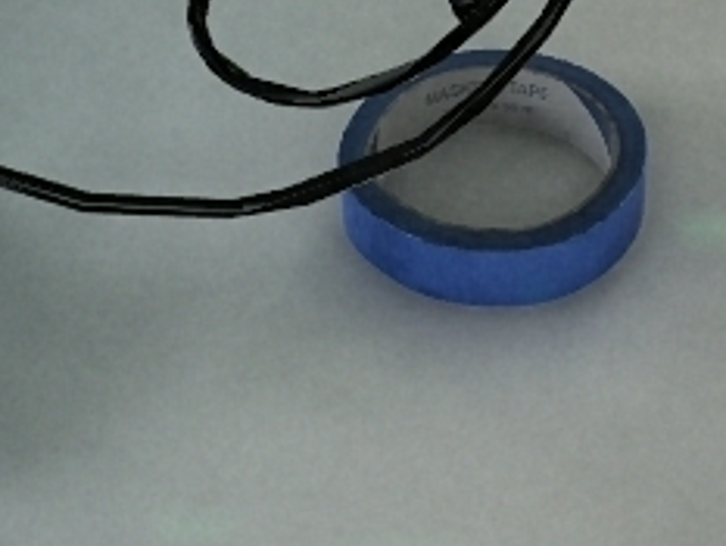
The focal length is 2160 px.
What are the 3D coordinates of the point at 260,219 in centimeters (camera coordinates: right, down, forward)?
(-3.3, -1.7, 69.9)

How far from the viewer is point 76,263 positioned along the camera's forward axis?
0.690 metres

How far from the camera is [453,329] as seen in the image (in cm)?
66.0

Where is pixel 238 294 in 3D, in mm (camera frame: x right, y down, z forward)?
(-39, 7, 676)

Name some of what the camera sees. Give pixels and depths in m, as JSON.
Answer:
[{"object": "blue masking tape", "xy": [602, 238], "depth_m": 0.659}]

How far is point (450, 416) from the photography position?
63.5 cm

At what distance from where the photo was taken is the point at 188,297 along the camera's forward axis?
0.676 m

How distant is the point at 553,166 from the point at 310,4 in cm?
12.2

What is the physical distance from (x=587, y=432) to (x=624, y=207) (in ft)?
0.249

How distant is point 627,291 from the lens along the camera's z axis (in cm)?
66.6

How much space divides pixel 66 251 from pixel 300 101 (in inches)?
8.44

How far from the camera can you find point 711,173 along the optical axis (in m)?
0.702

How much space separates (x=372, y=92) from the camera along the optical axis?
1.626ft

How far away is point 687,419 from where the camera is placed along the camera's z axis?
0.628 meters
